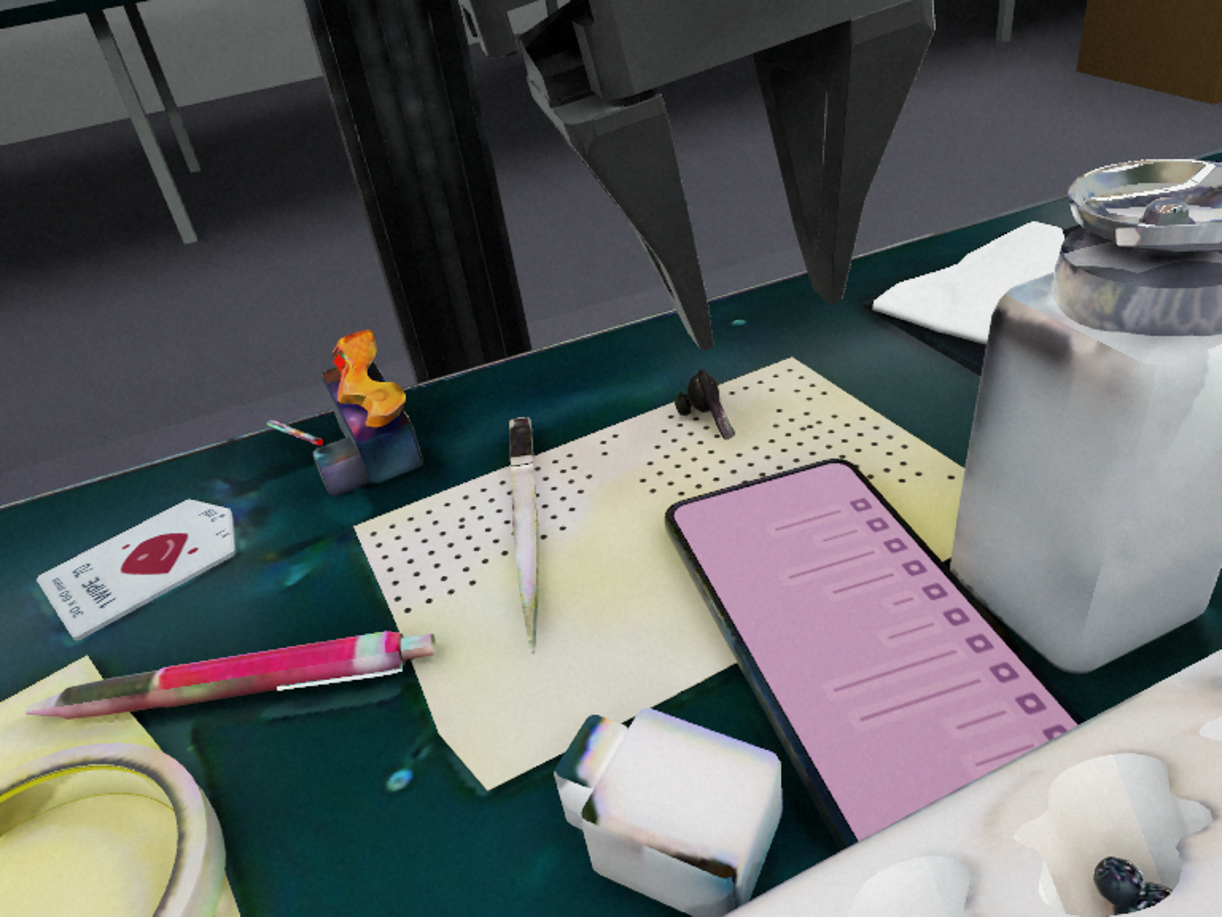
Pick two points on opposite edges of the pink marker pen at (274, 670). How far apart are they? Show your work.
Actual size: about 13.6 cm
Edge pixels: (25, 711), (435, 645)
Apparent size = sqrt((435 - 25)^2 + (711 - 645)^2) = 415 px
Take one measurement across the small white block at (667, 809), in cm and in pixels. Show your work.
Actual size: about 5.7 cm
Edge pixels: (555, 767), (769, 848)
Apparent size = sqrt((769 - 555)^2 + (848 - 767)^2) = 229 px
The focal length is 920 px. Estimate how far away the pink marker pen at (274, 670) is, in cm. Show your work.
Distance = focal length * actual size / apparent size = 920 * 13.6 / 415 = 30.1 cm
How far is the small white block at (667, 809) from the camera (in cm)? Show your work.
Distance = focal length * actual size / apparent size = 920 * 5.7 / 229 = 22.9 cm
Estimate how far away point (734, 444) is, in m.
0.378
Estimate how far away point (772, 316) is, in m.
0.470
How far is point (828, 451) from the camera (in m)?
0.366
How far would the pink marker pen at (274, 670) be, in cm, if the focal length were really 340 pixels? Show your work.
Distance = focal length * actual size / apparent size = 340 * 13.6 / 415 = 11.1 cm
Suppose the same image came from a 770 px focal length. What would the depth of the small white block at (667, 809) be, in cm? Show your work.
Distance = focal length * actual size / apparent size = 770 * 5.7 / 229 = 19.2 cm
